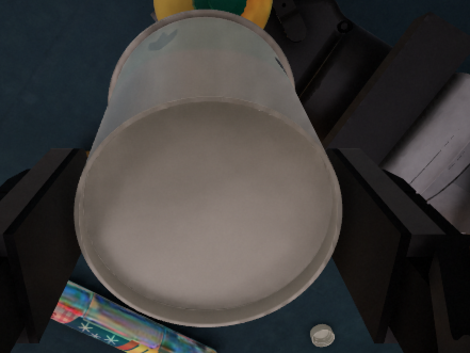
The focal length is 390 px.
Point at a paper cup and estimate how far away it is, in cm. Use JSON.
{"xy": [208, 188], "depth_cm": 7.8}
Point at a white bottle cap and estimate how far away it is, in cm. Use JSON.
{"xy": [322, 338], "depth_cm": 52.9}
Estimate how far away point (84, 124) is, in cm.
40.8
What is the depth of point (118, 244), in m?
0.084
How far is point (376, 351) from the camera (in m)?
0.546
